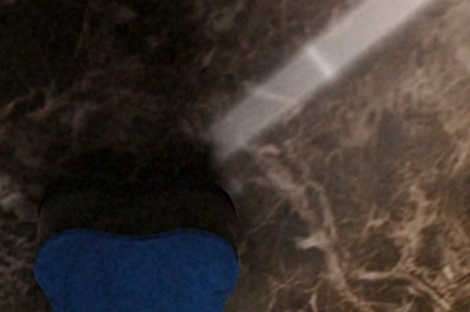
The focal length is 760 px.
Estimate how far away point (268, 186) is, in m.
0.156
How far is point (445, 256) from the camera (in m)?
0.169
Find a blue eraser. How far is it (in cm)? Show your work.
Position in the image: (111, 283)
Endpoints: (39, 286), (233, 286)
Size in the image = 233 - 39 = 194 px
Physical size ≈ 3.8 cm
Distance = focal length · physical size / size in the image = 760 · 3.8 / 194 = 14.9 cm
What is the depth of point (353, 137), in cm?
14.8
